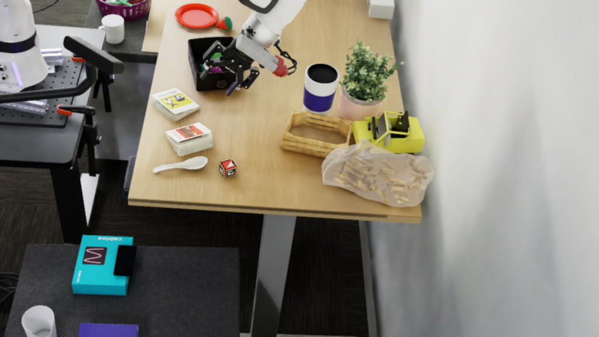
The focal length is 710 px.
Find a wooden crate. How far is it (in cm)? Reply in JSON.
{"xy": [315, 143], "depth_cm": 186.9}
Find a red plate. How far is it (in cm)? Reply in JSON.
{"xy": [202, 16], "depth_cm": 228.8}
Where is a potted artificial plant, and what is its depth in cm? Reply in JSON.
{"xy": [364, 75], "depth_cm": 189.0}
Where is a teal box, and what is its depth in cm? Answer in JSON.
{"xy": [97, 281], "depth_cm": 174.2}
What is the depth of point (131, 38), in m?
2.512
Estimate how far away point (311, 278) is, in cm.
256.9
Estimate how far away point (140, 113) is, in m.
2.652
